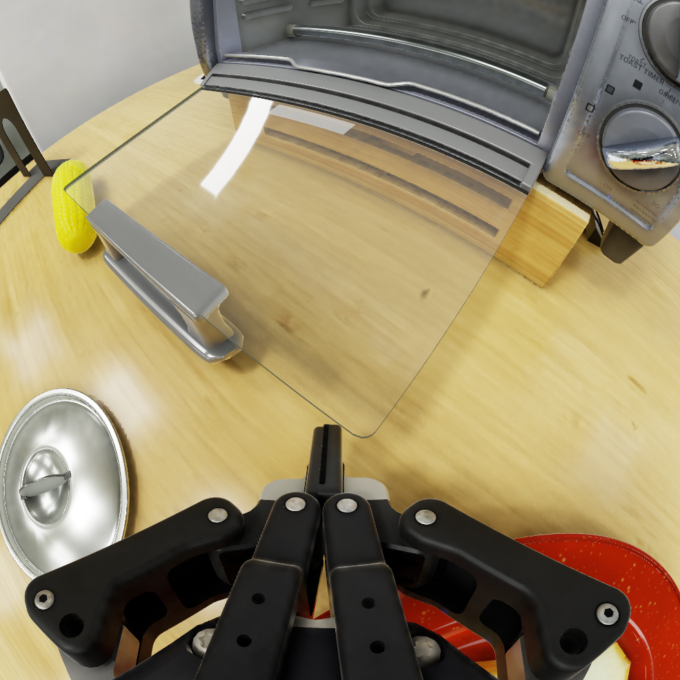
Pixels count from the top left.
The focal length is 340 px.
Prompt: the black bookend seen at x=45, y=167 further from lens than the silver pot lid seen at x=41, y=493
True or false?
Response: true

Prompt: What's the difference between how far point x=554, y=392 is and how far point x=449, y=509 is from the camera? (in millimeters)
Response: about 92 mm

Prompt: How much more distant from the viewpoint is point x=71, y=274 than point x=363, y=559? (in millimeters)
Response: about 150 mm

Prompt: What is the direct line distance between the black bookend seen at x=45, y=167 and the silver pot lid seen at x=41, y=493? (in millimeters)
Response: about 403 mm

Prompt: Of the two, point x=241, y=45 and point x=316, y=100, which is closest to the camera?
Response: point x=316, y=100

